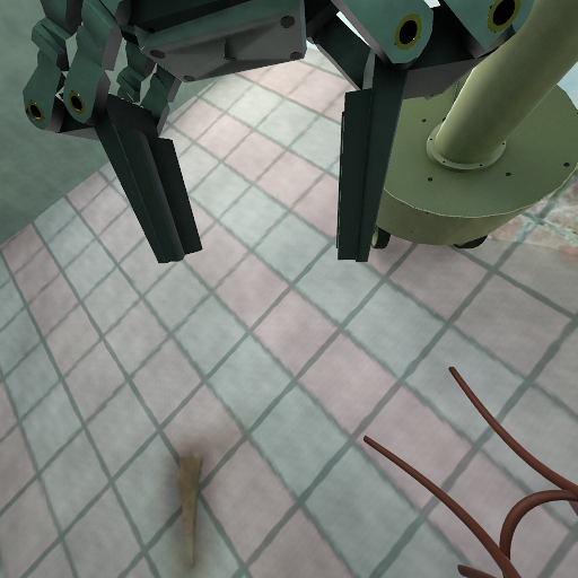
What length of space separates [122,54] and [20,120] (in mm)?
652

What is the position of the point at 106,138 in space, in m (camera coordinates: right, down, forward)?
(-0.072, -0.059, 0.077)

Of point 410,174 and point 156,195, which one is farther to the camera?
point 410,174

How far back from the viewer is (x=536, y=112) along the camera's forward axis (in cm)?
55.1

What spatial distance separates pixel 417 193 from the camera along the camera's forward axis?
555mm

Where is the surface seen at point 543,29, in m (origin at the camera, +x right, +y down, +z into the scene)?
(0.412, -0.419, 0.315)

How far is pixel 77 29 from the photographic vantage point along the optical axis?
6.2cm

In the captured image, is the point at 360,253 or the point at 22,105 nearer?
the point at 360,253

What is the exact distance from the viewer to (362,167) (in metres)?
0.067

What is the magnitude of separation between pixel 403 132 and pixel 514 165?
0.306 meters

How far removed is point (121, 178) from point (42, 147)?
6.349ft

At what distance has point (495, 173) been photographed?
530 mm

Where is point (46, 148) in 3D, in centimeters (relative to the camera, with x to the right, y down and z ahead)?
(-145.9, -84.7, 117.2)

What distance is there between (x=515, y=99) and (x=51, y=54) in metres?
0.700

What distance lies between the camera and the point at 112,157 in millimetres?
80

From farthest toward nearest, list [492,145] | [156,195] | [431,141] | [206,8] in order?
1. [431,141]
2. [492,145]
3. [156,195]
4. [206,8]

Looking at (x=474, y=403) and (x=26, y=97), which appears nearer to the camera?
(x=26, y=97)

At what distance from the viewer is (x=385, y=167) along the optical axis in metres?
0.065

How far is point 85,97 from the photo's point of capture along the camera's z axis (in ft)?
0.221

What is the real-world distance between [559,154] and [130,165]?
939 mm

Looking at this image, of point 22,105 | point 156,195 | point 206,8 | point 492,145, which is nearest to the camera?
point 206,8

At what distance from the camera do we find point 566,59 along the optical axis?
0.335m
